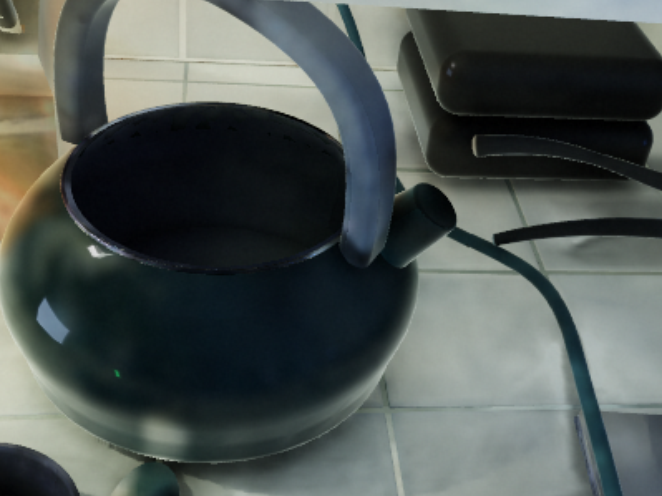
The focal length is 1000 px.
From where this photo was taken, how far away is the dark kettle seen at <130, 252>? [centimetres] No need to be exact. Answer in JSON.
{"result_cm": 42}

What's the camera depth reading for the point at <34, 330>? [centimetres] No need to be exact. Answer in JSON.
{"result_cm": 44}

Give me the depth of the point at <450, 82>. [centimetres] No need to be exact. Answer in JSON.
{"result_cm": 62}

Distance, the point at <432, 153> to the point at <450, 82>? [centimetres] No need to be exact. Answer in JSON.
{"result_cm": 6}

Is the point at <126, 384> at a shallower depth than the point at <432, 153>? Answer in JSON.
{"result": true}

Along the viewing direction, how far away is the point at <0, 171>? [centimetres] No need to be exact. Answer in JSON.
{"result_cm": 55}

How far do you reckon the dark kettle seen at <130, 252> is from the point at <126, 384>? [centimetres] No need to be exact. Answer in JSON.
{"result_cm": 5}

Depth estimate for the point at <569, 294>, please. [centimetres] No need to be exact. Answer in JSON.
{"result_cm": 59}

